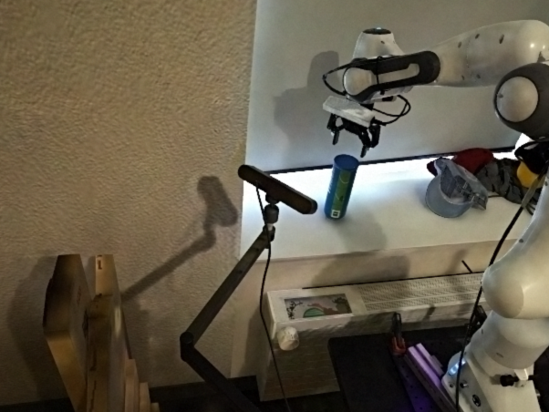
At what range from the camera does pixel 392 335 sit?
1156 mm

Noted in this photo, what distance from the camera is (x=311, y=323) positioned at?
133.1 centimetres

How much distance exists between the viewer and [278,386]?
1.545 metres

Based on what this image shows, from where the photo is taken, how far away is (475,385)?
92.2 cm

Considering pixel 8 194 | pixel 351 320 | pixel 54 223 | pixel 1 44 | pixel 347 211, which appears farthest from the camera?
pixel 347 211

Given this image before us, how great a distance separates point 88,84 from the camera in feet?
2.818

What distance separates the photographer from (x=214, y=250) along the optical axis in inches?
48.28

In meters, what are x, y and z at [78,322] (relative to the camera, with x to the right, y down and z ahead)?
(-0.411, 0.244, 0.922)

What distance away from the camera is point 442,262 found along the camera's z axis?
1475mm

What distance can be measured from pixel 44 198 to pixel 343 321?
2.956 ft

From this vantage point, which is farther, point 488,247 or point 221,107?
point 488,247

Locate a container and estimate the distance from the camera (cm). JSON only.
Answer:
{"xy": [339, 194], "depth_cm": 134.6}

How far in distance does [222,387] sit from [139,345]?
905 mm

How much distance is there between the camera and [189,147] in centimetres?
99.5

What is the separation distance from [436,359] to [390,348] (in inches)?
4.35

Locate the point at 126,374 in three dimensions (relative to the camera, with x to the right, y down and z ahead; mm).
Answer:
(-409, 464, 1217)

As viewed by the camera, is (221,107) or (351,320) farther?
(351,320)

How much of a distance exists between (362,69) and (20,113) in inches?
28.28
